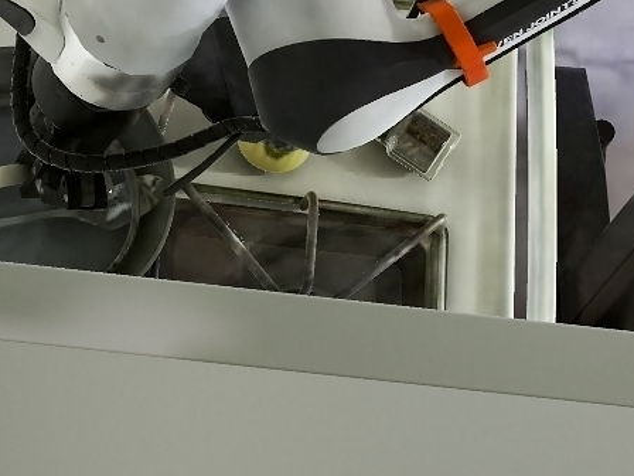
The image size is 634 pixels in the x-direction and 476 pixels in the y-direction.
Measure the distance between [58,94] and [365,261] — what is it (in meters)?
0.378

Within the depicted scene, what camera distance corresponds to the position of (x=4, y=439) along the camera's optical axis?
1207mm

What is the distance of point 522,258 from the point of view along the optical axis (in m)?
3.013

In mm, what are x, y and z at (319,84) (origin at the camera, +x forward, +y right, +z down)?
(1572, 1, -89)

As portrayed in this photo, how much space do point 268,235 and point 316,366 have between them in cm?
73.3

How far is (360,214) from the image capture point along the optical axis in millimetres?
1982

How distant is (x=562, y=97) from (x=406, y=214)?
1.013m

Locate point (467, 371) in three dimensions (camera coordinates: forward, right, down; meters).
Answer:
(1.265, 0.071, 0.063)

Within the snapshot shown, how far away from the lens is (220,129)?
168.9cm

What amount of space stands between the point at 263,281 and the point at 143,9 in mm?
378

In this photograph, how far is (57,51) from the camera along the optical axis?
164.8 centimetres

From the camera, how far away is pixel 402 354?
1.261 meters

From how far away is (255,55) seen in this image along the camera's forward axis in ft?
5.269

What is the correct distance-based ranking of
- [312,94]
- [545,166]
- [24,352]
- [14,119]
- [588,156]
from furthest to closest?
[588,156] → [545,166] → [14,119] → [312,94] → [24,352]

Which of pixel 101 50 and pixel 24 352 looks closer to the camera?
pixel 24 352

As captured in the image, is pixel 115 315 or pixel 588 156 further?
pixel 588 156

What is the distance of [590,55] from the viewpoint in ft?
10.268
